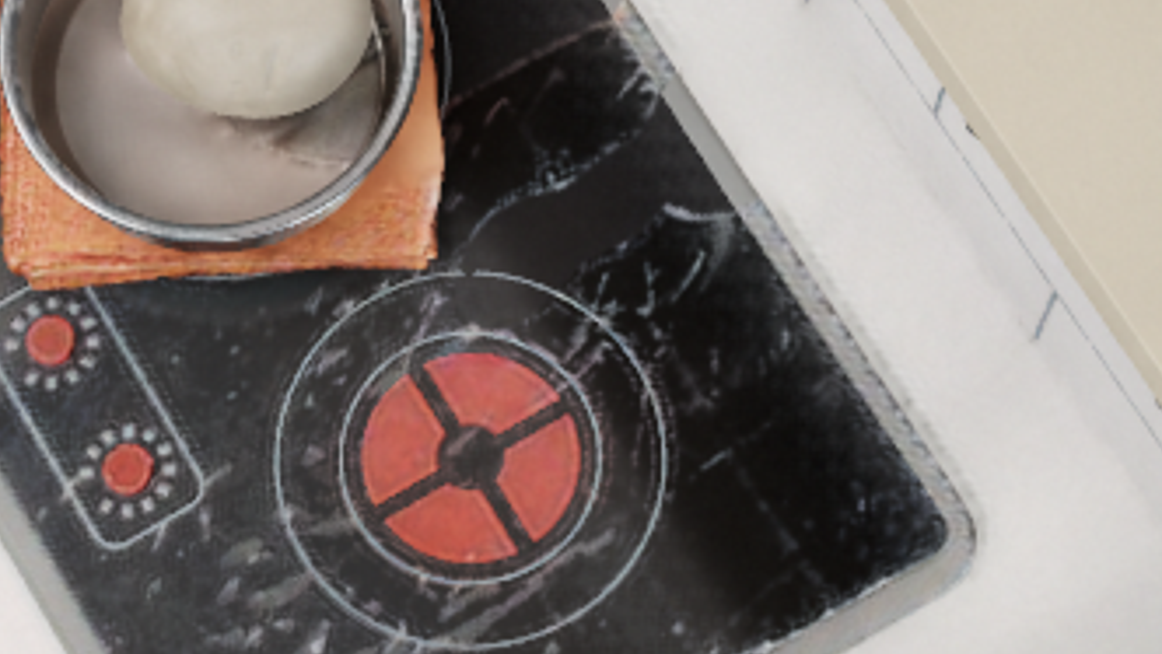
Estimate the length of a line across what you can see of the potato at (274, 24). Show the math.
Physical span ≈ 5.9 cm
Endpoints: (119, 24), (370, 24)
Span in pixels = 370 - 119 = 251 px
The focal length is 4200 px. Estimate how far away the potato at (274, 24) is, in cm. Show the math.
Depth = focal length × physical span / span in pixels = 4200 × 5.9 / 251 = 98.7 cm
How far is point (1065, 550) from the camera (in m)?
0.969
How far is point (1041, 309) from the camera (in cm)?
96.8
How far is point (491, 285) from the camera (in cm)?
99.4
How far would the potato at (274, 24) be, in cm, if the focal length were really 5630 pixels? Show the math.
Depth = focal length × physical span / span in pixels = 5630 × 5.9 / 251 = 132.3 cm
